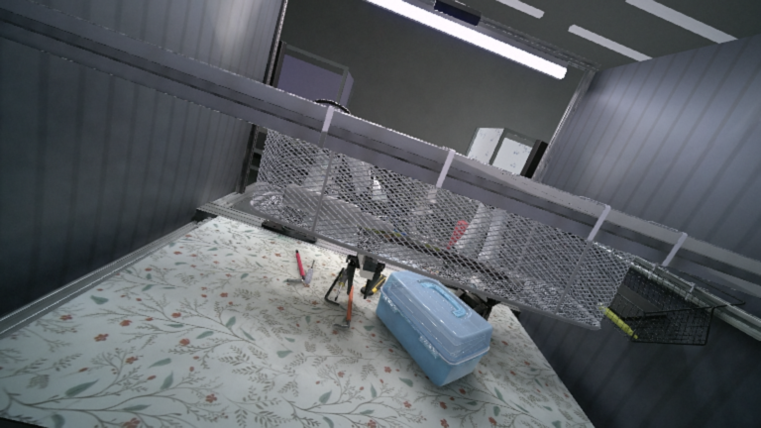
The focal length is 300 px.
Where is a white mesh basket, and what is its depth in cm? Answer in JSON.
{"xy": [325, 126], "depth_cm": 22.5}
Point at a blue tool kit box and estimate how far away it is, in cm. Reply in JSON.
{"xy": [437, 321], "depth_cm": 64.1}
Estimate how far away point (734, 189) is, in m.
0.613
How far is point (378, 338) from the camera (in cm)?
71.8
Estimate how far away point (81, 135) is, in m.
0.524
